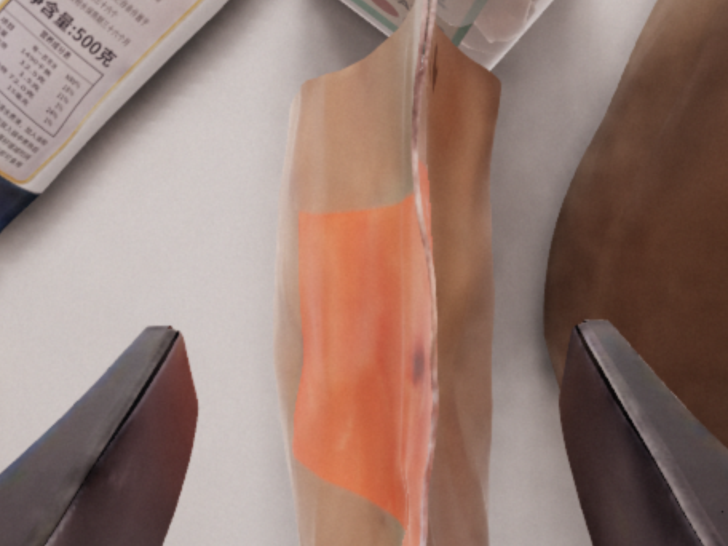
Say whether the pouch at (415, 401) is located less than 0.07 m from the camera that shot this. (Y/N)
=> N
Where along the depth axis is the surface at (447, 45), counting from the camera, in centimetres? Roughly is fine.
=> about 13 cm
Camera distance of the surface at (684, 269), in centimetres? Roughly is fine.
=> about 16 cm
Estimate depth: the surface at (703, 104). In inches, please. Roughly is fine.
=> about 7 in
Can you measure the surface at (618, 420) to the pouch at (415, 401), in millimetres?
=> about 36 mm
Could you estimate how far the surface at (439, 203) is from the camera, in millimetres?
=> about 138 mm
